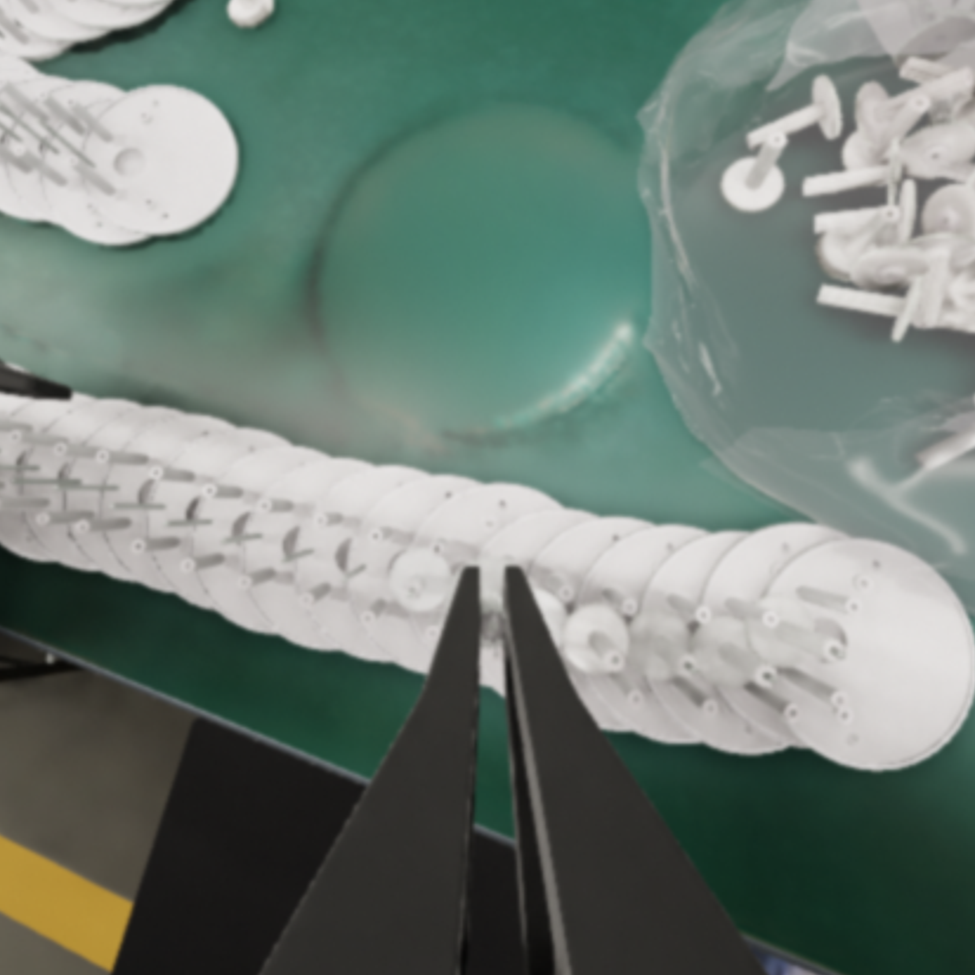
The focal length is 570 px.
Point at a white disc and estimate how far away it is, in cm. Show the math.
Location: (468, 532)
Edges: (463, 491), (490, 537)
Size in pixels = sqrt((490 - 463)**2 + (537 - 491)**2) = 53 px
Real size ~ 1.8 cm
Distance from the camera = focal length * real size / size in pixels = 570 * 1.8 / 53 = 19.4 cm
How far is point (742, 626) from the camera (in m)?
0.170
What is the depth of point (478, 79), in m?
0.231
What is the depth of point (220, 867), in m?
0.687
